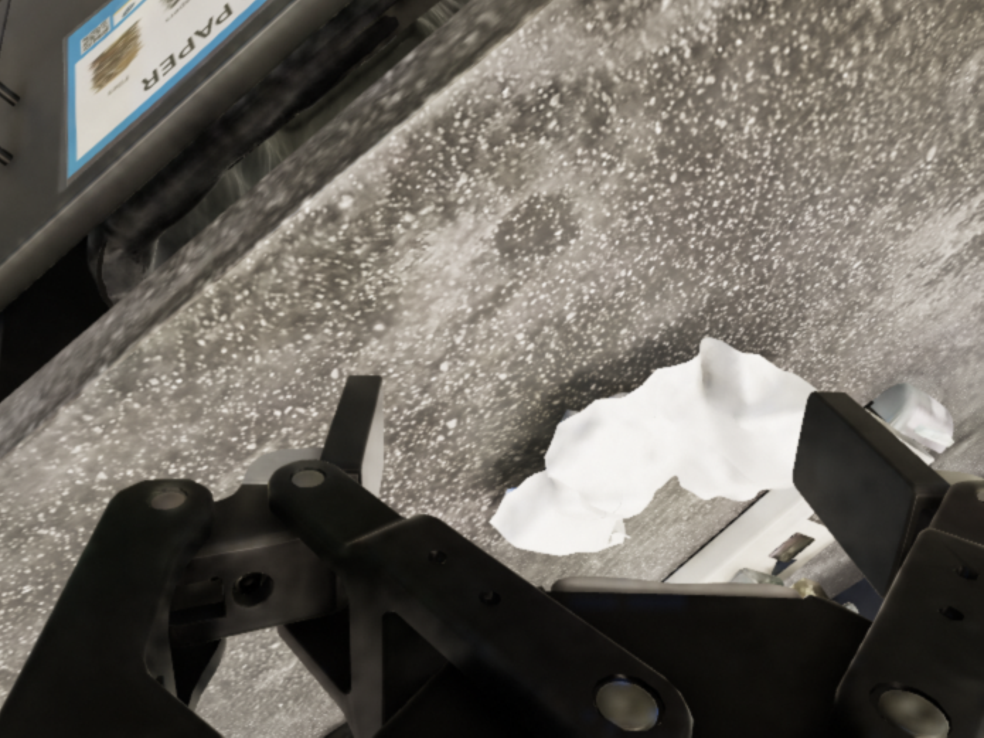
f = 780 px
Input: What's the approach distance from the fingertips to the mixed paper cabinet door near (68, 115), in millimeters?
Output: 348 mm
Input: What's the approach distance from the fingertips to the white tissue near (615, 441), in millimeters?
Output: 147 mm
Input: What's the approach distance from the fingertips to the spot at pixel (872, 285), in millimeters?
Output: 230 mm
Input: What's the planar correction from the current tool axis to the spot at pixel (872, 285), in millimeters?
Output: right: 187 mm, then down: 46 mm
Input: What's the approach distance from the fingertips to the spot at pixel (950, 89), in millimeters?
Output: 191 mm
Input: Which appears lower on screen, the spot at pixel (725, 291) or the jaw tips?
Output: the jaw tips
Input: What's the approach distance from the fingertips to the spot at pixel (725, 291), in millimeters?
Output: 193 mm
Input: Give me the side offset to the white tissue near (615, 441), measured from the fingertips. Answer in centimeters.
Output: right: 4.3 cm
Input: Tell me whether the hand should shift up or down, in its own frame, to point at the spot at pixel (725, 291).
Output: down
